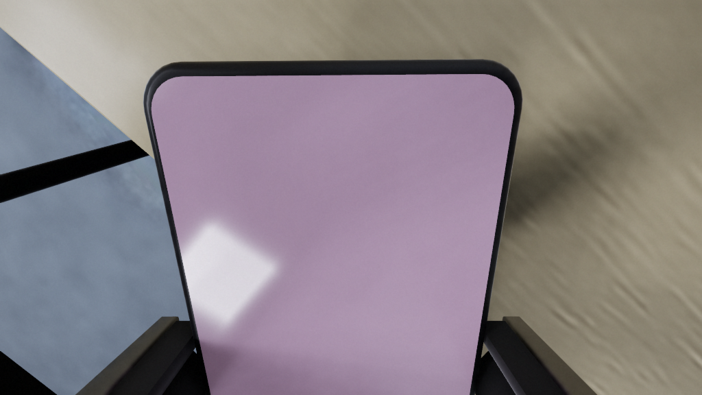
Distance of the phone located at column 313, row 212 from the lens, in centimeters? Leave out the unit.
5.2
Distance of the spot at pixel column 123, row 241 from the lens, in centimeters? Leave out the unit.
106.1
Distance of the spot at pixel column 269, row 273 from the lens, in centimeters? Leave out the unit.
5.6
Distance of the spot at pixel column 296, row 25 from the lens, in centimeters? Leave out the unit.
9.7
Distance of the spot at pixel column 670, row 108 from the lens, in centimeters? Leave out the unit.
8.9
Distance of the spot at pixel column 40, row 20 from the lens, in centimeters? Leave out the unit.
10.8
